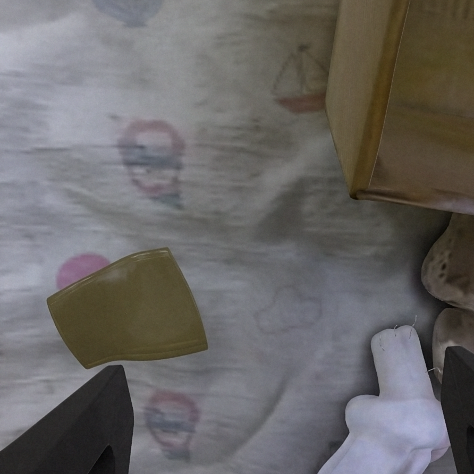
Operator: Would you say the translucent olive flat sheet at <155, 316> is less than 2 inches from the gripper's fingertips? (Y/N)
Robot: N.
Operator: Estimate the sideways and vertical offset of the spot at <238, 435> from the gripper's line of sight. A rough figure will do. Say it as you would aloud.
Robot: Left: one inch and down: three inches.
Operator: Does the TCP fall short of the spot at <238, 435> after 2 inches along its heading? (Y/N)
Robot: Y.
